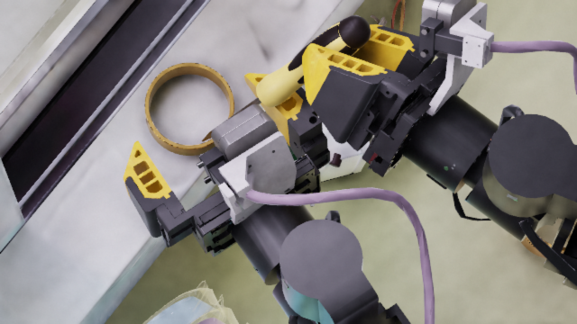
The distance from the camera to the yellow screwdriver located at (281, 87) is 1.40 metres.
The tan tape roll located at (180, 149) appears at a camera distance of 1.47 metres.
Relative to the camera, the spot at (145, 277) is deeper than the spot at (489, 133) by 0.27 metres.
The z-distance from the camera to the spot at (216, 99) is 1.50 metres.
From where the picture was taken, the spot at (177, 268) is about 1.60 metres away.
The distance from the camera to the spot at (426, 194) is 1.63 metres.
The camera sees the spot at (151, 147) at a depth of 1.49 metres.
